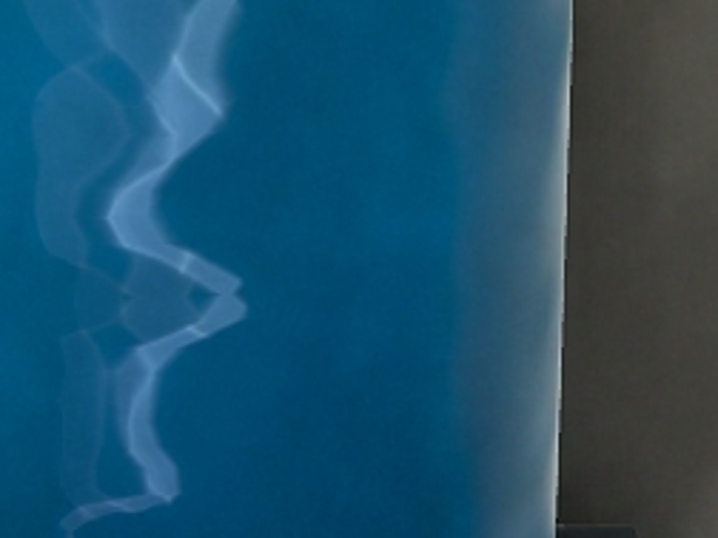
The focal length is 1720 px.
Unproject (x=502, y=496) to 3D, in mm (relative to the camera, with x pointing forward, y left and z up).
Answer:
(101, -8, -13)

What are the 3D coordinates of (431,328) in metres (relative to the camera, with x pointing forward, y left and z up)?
(0.092, -0.004, -0.003)

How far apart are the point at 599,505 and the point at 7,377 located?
6.8 centimetres

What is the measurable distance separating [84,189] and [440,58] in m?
0.02

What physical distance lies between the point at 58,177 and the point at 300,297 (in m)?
0.01

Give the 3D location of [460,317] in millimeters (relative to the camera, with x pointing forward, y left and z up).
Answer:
(93, -5, -3)

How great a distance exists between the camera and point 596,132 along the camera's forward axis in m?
0.13

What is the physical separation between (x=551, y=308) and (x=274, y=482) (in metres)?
0.02

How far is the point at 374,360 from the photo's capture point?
0.298ft

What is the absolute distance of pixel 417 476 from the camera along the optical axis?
9.5 centimetres

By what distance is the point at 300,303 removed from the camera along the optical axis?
0.09 meters

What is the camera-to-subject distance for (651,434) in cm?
14.2

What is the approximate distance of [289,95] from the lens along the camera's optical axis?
83mm

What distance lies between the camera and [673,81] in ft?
0.42

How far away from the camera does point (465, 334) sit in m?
0.09

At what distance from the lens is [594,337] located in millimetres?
138

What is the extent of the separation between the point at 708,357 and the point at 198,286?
6.4 cm
